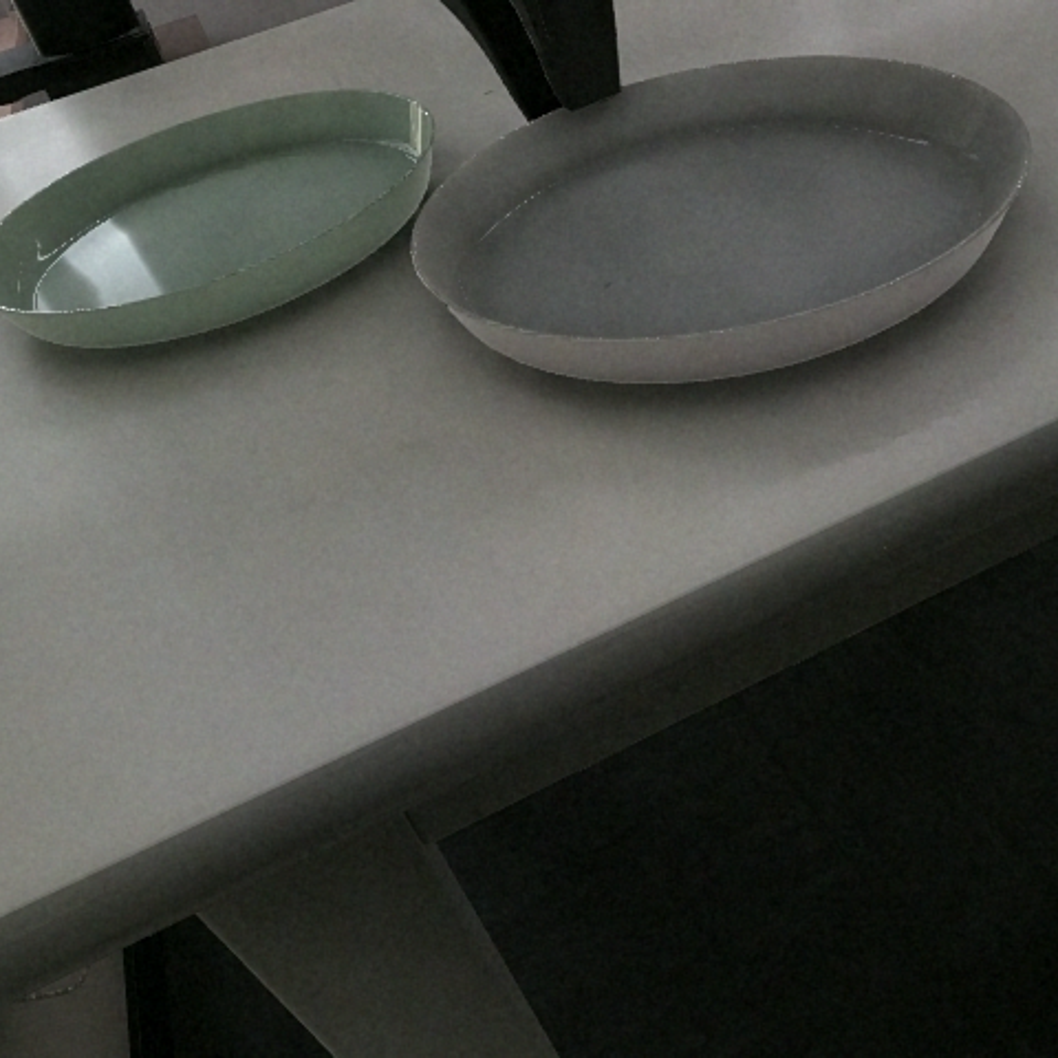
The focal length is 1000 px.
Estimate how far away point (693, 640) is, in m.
0.22
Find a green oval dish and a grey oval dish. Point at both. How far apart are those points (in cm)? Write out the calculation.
Green oval dish: pixel (65, 247), depth ≈ 42.1 cm
Grey oval dish: pixel (679, 283), depth ≈ 29.6 cm
Gap in the image plane ≈ 25.2 cm
Depth gap = 42.1 - 29.6 = 12.5 cm
Distance = sqrt(gap in the image plane^2 + depth gap^2) = sqrt(25.2^2 + 12.5^2) = 28.1 cm
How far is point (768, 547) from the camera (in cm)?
21.4
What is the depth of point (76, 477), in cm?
29.2
